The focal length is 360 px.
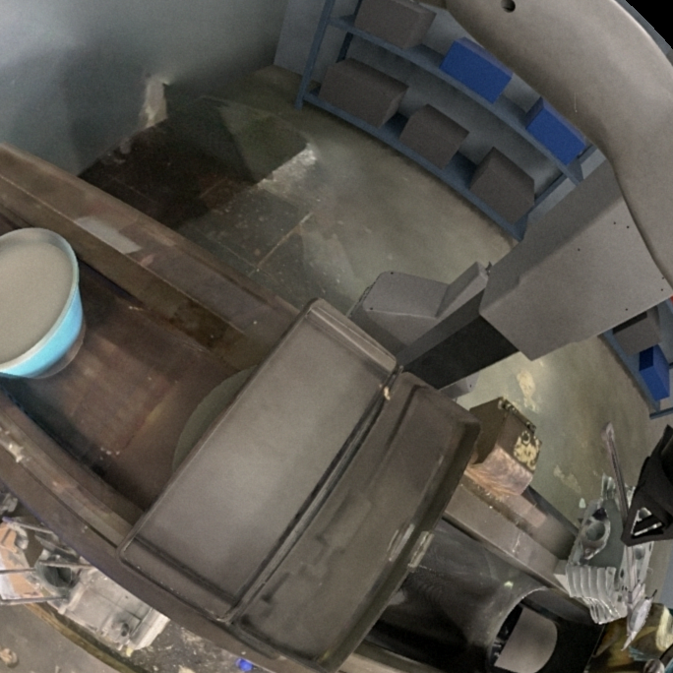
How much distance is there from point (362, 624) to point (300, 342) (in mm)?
279

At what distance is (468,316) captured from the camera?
2.495 ft

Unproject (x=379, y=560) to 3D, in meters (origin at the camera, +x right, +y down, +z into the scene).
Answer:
(0.048, 0.207, 0.292)

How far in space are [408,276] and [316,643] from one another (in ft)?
3.591

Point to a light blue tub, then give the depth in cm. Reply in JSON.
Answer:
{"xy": [20, 336], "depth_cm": 23.2}

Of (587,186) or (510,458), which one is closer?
(510,458)

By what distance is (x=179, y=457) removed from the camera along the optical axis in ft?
0.921

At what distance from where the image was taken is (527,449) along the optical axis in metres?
0.382

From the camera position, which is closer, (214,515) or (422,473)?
(214,515)

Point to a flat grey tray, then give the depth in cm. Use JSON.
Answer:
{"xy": [280, 484], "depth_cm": 29.0}

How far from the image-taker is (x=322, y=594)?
26.2 cm

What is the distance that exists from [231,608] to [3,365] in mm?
288

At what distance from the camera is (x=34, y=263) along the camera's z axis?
26.2 cm

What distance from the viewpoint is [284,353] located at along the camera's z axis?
0.341m

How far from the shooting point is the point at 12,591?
34.4cm

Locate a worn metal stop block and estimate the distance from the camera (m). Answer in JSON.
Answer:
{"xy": [515, 435], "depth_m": 0.382}

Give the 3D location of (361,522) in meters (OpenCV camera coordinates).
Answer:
(0.028, 0.170, 0.301)

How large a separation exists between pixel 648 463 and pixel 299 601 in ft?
1.143

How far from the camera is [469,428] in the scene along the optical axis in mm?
373

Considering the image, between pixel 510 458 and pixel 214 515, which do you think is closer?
pixel 214 515
